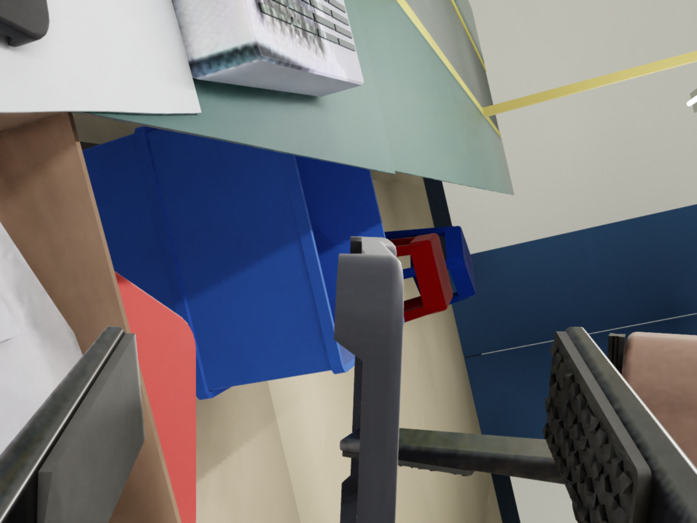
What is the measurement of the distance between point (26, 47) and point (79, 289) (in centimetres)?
13.1

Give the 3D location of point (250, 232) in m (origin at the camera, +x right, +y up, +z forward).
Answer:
(-0.169, 0.050, 1.398)

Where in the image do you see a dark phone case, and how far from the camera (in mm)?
(358, 286), 147 mm

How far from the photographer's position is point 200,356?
1.439m

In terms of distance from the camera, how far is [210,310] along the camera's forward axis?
56.31 inches

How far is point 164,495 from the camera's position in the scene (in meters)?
0.422

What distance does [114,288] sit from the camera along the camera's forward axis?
41.4 cm

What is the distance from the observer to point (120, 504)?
0.429 m

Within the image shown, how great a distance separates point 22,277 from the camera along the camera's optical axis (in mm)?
370

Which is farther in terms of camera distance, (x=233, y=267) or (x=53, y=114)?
(x=233, y=267)

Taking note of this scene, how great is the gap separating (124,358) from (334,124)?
2.345 ft

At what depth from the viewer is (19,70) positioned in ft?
1.086

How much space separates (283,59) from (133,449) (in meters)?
0.419

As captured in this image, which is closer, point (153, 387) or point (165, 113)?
point (165, 113)

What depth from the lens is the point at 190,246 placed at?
4.695 ft

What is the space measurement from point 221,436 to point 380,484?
6.515 ft

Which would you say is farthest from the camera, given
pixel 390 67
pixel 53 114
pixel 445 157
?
pixel 445 157

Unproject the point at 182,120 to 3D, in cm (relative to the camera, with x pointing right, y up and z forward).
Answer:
(-9.9, 8.3, 48.0)
